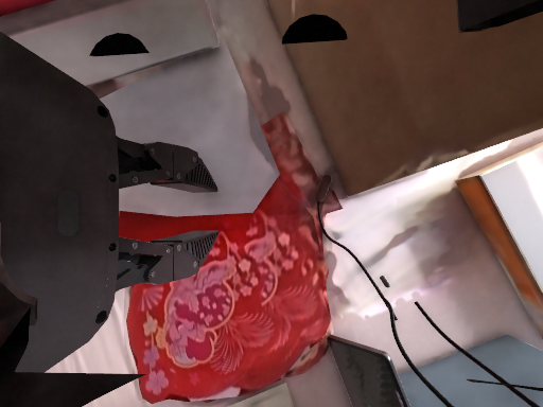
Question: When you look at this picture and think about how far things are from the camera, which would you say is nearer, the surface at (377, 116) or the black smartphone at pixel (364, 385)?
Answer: surface at (377, 116)

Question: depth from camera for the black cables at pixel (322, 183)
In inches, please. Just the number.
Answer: 9.2

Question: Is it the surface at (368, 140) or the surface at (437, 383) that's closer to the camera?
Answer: surface at (368, 140)

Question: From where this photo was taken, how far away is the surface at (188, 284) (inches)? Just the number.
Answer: 9.1

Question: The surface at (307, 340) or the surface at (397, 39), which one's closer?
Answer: surface at (397, 39)

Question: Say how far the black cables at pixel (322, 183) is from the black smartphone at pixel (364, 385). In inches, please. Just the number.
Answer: 8.4

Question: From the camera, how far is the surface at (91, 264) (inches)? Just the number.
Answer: 2.4

